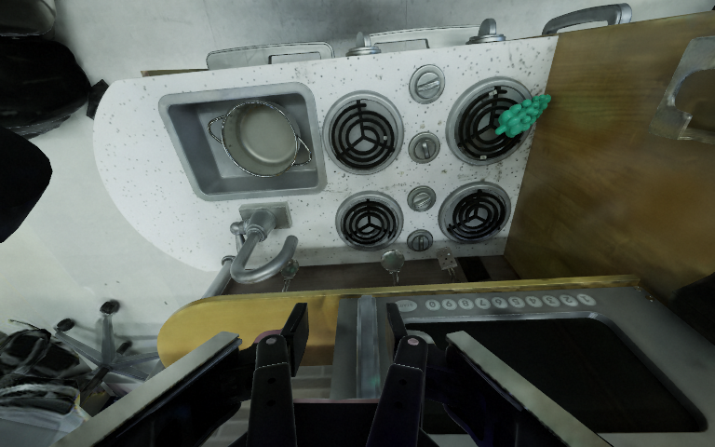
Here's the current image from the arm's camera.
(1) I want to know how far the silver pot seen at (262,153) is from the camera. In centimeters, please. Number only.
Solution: 52.5
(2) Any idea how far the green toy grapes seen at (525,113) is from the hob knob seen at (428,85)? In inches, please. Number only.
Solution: 5.5
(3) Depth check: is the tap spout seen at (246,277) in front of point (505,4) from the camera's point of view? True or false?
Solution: true
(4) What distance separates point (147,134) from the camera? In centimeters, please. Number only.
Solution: 44.7
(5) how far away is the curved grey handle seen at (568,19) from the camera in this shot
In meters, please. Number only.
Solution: 0.403
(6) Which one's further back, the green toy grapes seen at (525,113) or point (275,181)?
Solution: point (275,181)
